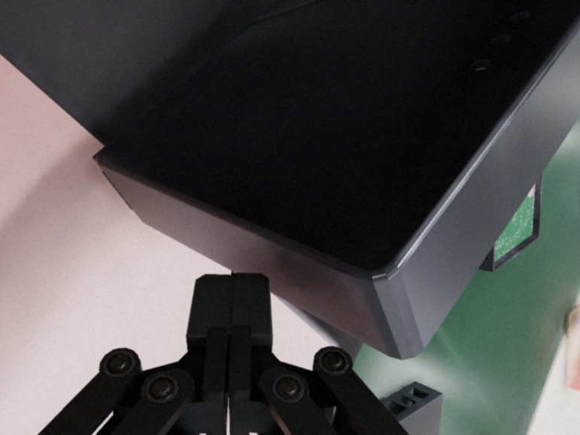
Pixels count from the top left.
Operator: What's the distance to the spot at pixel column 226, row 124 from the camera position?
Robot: 5.4 in.
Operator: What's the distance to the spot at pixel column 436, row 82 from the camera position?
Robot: 4.6 in.
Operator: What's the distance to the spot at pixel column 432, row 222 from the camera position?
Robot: 3.6 in.
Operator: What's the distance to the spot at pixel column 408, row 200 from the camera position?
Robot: 3.7 in.
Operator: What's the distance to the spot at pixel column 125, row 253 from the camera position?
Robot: 7.4 in.
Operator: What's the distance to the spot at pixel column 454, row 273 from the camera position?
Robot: 4.1 in.
